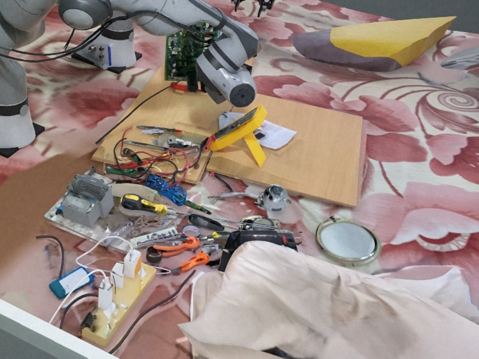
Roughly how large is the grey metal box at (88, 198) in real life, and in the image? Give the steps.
Physical span: about 12.2 cm
Opposite edges: (79, 223), (97, 178)
Span in pixels = sqrt((97 - 79)^2 + (223 - 178)^2) = 48 px
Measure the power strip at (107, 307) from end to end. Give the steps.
Physical span: about 21.7 cm
Opposite edges: (86, 338), (141, 260)
Span in pixels = sqrt((141 - 86)^2 + (338 - 260)^2) = 95 px
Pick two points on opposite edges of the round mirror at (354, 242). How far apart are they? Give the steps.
Physical span: about 16.1 cm
Opposite edges: (316, 230), (376, 250)
Span in pixels = sqrt((376 - 316)^2 + (250 - 230)^2) = 63 px
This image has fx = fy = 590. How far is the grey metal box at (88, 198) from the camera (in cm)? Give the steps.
Depth = focal length * physical span / span in pixels = 590 * 12.2 / 48 = 150.0 cm
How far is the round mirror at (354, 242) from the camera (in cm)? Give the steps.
Depth = focal length * physical span / span in pixels = 590 * 16.1 / 63 = 150.8 cm
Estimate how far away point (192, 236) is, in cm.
146.5
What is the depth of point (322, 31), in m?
2.541
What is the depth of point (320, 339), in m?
1.145
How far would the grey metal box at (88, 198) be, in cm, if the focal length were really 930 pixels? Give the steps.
Depth = focal length * physical span / span in pixels = 930 * 12.2 / 48 = 236.4 cm
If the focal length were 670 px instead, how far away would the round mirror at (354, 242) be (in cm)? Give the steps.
Depth = focal length * physical span / span in pixels = 670 * 16.1 / 63 = 171.2 cm
